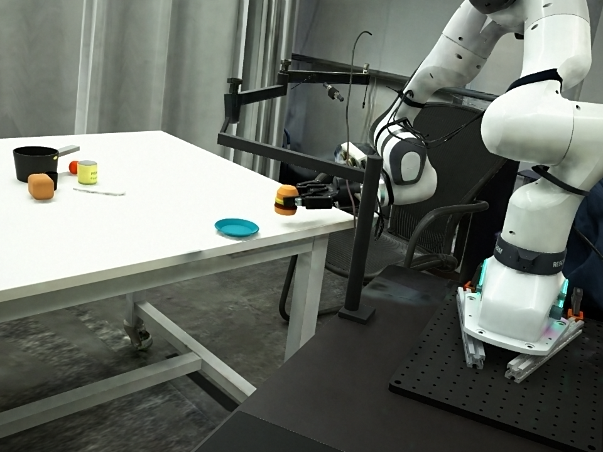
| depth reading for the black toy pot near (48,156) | 1.54 m |
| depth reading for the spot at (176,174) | 1.75 m |
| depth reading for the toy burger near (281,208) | 1.45 m |
